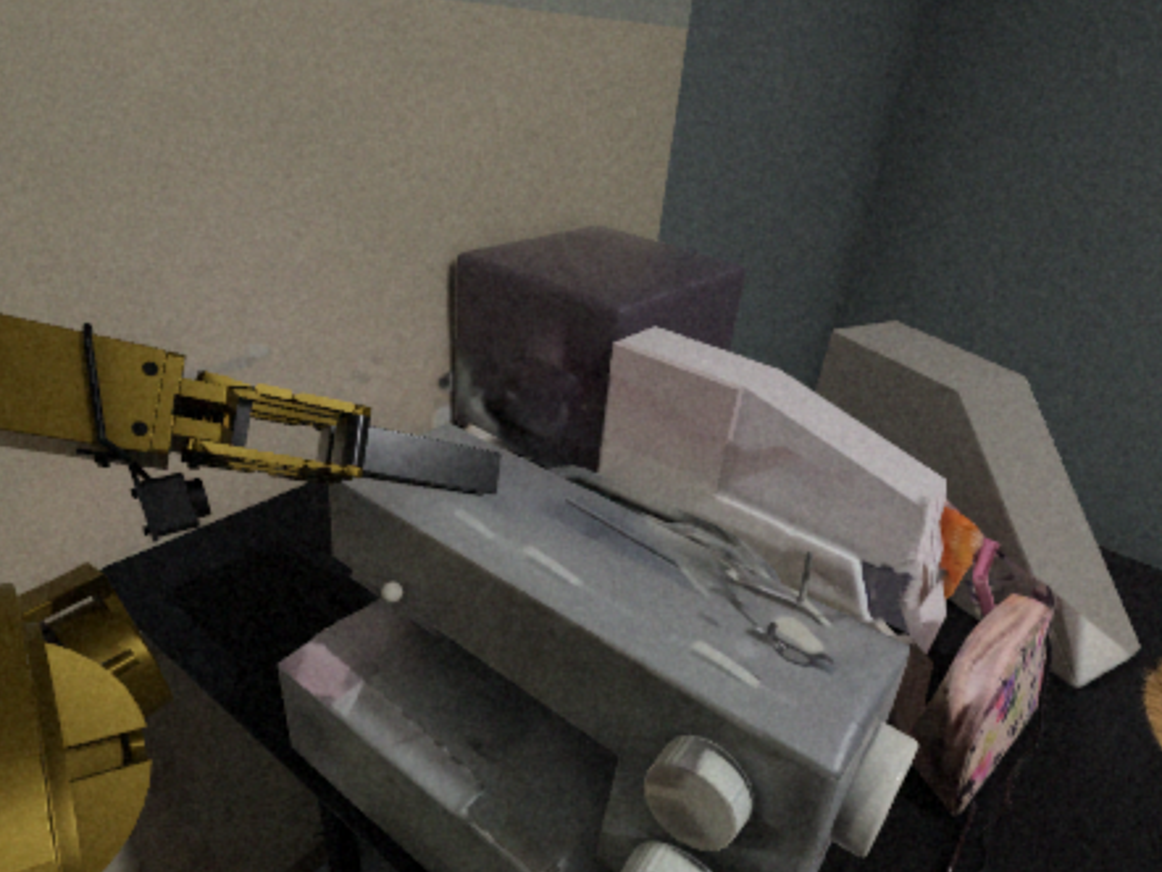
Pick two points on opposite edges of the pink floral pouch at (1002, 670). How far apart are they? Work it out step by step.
Actual size ≈ 20.2 cm
Opposite edges: (930, 786), (1043, 606)
Size in pixels = sqrt((1043 - 930)^2 + (786 - 606)^2) = 213 px
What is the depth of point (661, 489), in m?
0.911
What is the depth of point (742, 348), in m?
2.084
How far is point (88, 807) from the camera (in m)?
0.217
